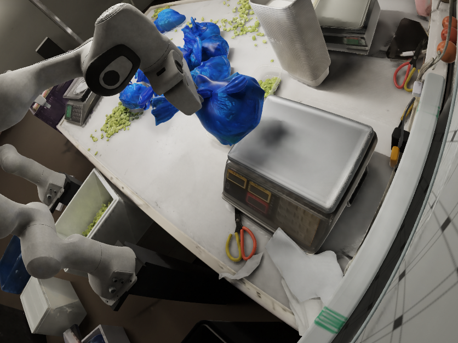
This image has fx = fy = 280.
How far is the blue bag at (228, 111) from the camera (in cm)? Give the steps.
Actual span: about 16.9 cm
Edge pixels: (228, 144), (230, 75)
Span in pixels = sqrt((230 - 228)^2 + (144 - 75)^2) = 69 px
Distance = focal length * actual span / span in pixels = 280 * 16.9 / 69 = 68.6 cm
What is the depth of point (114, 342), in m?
1.436
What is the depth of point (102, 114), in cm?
158.0
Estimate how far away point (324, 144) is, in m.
0.609
